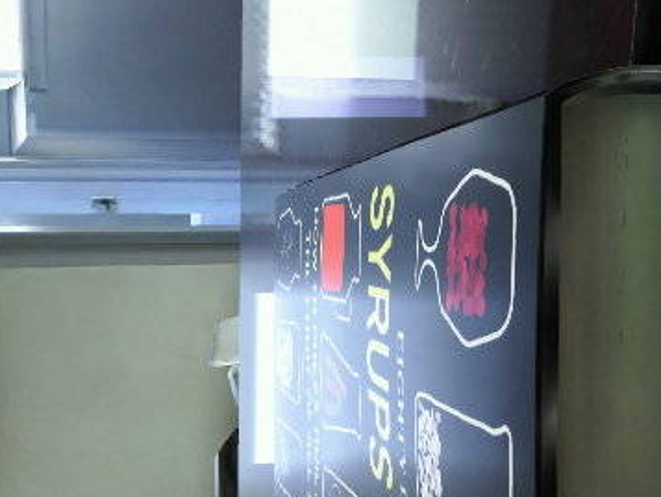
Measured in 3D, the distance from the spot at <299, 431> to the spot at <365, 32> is 13.2cm.
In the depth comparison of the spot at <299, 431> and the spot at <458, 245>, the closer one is the spot at <458, 245>.
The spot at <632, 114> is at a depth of 11.3cm.
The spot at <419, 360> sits 15.2cm from the camera.
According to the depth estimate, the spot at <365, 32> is 29.3cm from the camera.
